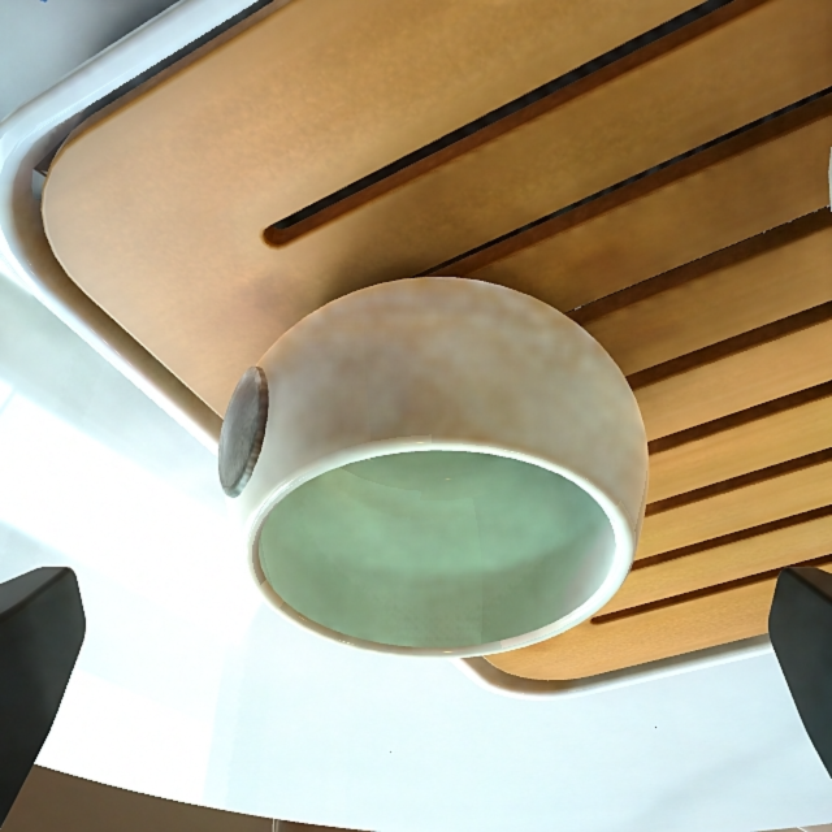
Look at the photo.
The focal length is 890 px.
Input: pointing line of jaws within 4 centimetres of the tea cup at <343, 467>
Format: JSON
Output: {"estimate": true}
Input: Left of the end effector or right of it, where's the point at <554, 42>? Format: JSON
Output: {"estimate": "right"}
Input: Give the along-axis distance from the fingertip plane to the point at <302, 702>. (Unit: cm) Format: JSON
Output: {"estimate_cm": 14.1}
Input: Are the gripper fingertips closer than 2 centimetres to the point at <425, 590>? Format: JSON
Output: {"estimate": false}
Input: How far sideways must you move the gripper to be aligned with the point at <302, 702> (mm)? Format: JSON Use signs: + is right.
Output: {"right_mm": -41}
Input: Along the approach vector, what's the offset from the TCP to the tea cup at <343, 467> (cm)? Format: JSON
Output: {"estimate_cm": 5.3}
